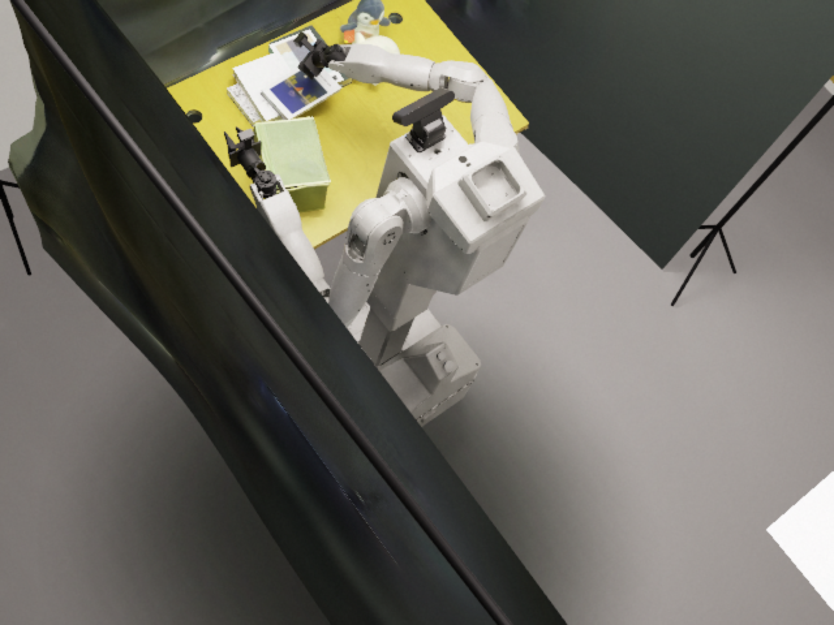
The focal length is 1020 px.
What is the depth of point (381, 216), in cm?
265.7
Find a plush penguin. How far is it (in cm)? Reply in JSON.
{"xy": [366, 16], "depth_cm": 358.1}
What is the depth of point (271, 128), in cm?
333.6
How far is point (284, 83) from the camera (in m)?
3.507
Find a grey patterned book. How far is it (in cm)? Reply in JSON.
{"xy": [244, 110], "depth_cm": 351.6}
